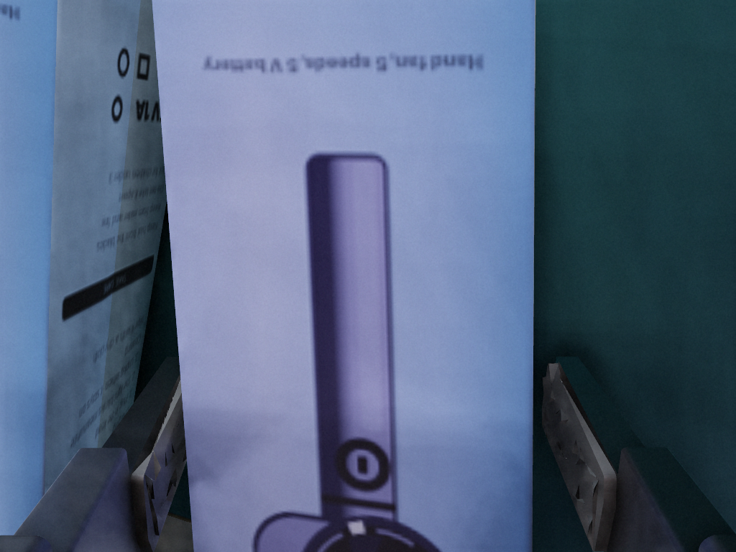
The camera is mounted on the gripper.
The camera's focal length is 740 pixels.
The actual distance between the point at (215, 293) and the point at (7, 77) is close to 5.2 centimeters.
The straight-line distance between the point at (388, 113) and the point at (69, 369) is 8.1 centimeters.
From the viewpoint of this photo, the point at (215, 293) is 12.3 centimeters away.
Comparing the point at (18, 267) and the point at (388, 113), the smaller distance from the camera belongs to the point at (388, 113).
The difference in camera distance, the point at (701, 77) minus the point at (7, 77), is 2.4 centimeters.
